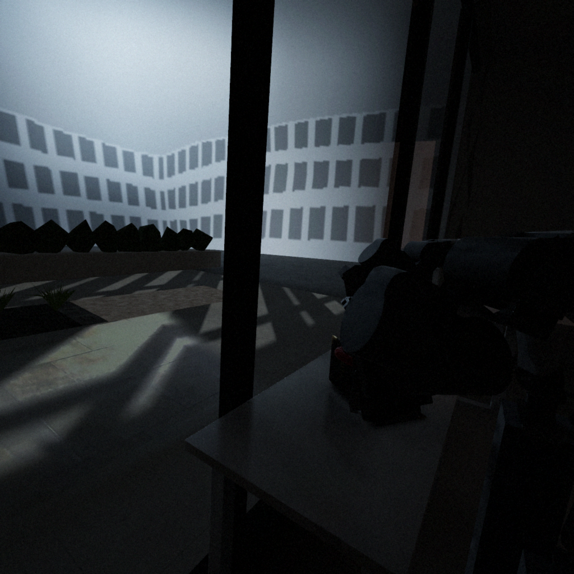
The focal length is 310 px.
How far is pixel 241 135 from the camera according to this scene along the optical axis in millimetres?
734

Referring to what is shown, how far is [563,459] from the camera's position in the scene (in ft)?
2.28

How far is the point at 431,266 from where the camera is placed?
1.970ft

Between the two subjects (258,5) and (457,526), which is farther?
(457,526)

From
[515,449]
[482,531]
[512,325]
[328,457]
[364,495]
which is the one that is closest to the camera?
[512,325]

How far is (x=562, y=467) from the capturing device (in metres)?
0.70

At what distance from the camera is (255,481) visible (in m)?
0.57

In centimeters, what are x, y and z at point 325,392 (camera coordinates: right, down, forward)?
(11.2, 30.1, 90.1)

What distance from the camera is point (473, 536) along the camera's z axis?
36.41 inches

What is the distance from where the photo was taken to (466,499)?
1.48 metres

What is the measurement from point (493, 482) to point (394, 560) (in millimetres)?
493

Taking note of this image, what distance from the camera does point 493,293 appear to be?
0.723 feet

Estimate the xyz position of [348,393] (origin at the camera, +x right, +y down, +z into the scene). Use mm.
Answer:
(164, 283, 832)

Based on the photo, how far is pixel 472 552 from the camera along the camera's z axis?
88.0 cm

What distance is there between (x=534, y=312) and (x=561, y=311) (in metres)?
0.02

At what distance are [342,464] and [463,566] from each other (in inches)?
41.05

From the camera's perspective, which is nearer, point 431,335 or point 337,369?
point 431,335

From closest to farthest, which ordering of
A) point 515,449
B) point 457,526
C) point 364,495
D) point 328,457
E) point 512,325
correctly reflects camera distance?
point 512,325, point 364,495, point 328,457, point 515,449, point 457,526

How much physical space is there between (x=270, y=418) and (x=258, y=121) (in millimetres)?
694

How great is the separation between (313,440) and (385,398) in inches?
17.49

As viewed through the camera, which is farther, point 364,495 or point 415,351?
point 364,495

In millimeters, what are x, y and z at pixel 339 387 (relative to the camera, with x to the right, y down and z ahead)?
(146, 281, 878)

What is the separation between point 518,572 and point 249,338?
624 mm
